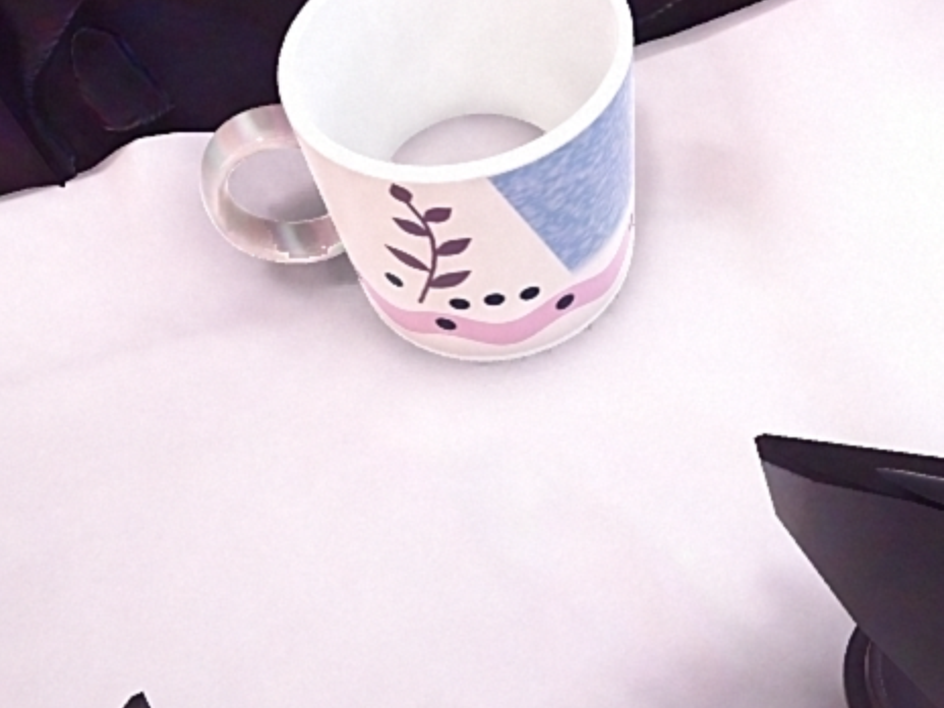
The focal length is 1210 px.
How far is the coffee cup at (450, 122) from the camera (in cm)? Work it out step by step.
True size ≈ 9.7 cm
Opposite edges: (287, 33), (632, 221)
Size in pixels = √((632 - 287)² + (221 - 33)²) = 393 px
Depth = focal length × true size / size in pixels = 1210 × 9.7 / 393 = 29.9 cm
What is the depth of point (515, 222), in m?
0.271
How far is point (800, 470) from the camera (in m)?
0.124
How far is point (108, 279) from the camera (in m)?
0.345
